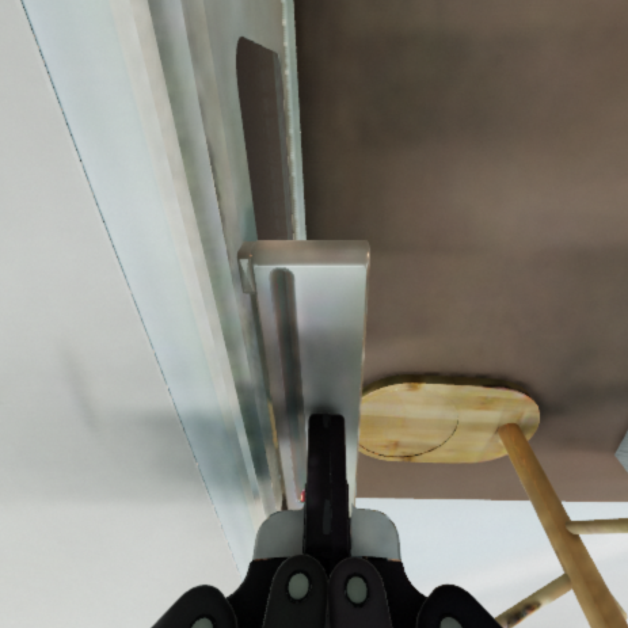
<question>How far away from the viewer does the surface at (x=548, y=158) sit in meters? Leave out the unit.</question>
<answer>0.222</answer>
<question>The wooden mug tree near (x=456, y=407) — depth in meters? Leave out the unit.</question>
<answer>0.364</answer>
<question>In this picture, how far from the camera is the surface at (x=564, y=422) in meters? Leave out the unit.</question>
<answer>0.393</answer>
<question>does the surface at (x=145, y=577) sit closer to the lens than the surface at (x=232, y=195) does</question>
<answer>No</answer>
